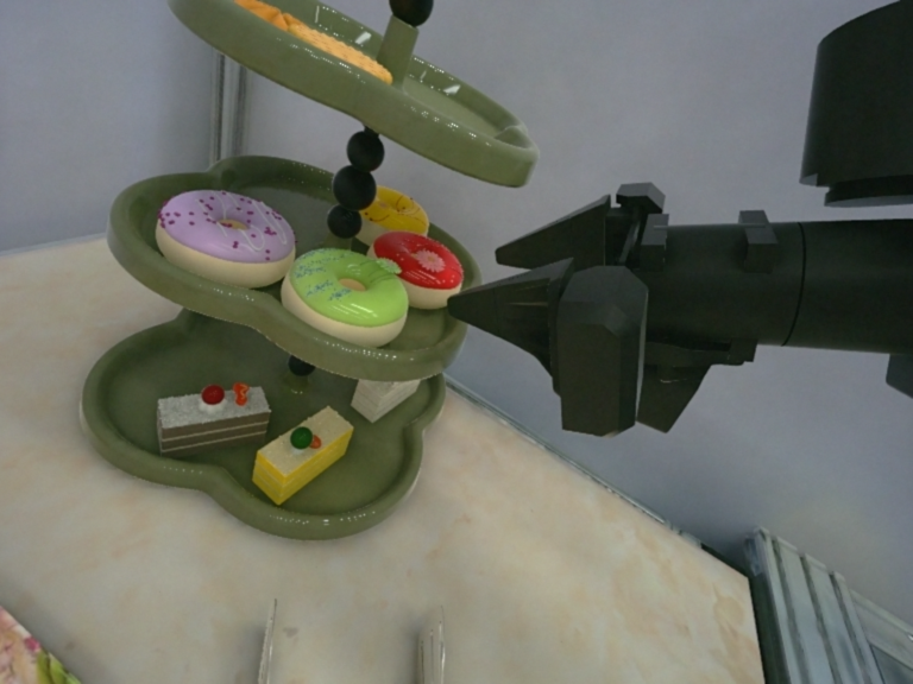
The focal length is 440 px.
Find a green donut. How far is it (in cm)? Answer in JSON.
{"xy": [371, 304], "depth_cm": 23.0}
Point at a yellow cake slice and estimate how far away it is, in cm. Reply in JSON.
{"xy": [283, 476], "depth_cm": 27.9}
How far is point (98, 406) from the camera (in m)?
0.290
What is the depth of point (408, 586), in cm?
29.0
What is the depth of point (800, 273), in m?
0.178
